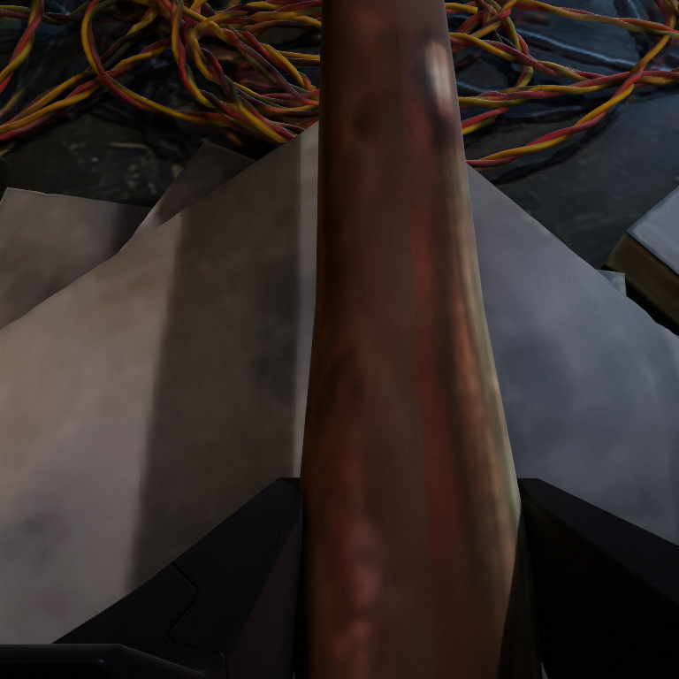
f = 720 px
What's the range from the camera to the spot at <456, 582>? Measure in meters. Maybe 0.088 m.
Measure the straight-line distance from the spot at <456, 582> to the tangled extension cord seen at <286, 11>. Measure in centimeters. The distance is about 26.3 cm.
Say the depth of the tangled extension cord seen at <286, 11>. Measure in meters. The depth is 0.292 m.
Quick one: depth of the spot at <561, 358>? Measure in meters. About 0.170 m.
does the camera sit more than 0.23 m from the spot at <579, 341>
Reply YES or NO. NO
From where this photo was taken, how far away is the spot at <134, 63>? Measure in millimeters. That's 290 mm.
